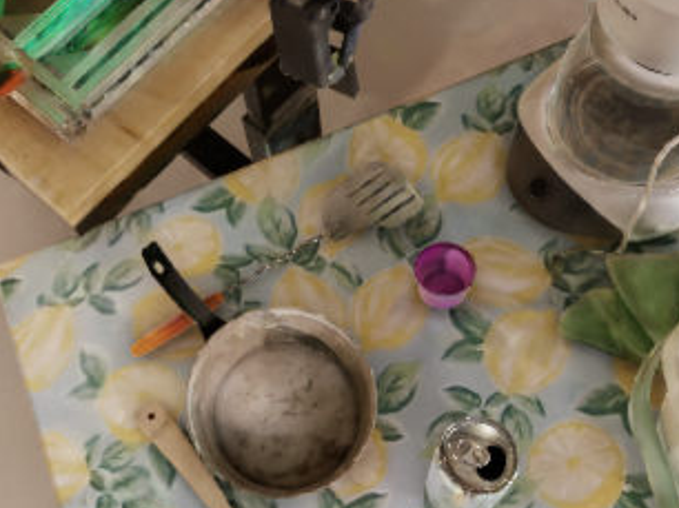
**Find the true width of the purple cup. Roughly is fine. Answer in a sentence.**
The breadth of the purple cup is about 2 inches.

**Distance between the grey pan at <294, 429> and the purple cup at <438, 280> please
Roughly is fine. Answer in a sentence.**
A straight line from the grey pan at <294, 429> to the purple cup at <438, 280> would be 7 inches long.

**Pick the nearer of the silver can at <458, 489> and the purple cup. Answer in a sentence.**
Of the silver can at <458, 489> and the purple cup, the one in front from the camera's view is the silver can.

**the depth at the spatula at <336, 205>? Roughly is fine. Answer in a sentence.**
The camera is separated from the spatula at <336, 205> by 34 inches.

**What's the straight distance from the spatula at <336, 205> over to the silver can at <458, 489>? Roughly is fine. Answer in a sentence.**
Between the spatula at <336, 205> and the silver can at <458, 489>, the distance is 13 inches.

